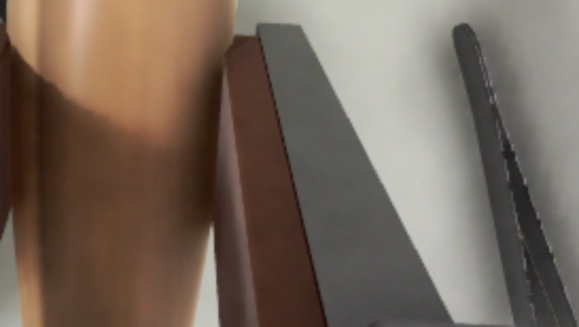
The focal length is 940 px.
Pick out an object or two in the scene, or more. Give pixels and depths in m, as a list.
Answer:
- wooden handled awl (109, 219): 0.072 m

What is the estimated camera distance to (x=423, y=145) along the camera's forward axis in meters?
0.191

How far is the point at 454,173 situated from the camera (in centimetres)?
19.4

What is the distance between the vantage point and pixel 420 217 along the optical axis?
196mm

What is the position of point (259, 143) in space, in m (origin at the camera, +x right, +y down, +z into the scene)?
(-0.002, -0.001, 0.060)

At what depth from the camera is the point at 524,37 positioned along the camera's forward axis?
18.9cm

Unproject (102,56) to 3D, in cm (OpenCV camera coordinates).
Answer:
(-1.4, -0.8, 6.8)

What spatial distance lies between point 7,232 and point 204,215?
114mm

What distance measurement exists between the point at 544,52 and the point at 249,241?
15.1 cm

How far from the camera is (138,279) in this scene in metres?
0.074

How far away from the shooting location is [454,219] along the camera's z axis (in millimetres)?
197

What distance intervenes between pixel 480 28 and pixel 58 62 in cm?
13.1

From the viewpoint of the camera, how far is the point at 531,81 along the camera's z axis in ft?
0.628

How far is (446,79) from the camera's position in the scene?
0.617 ft
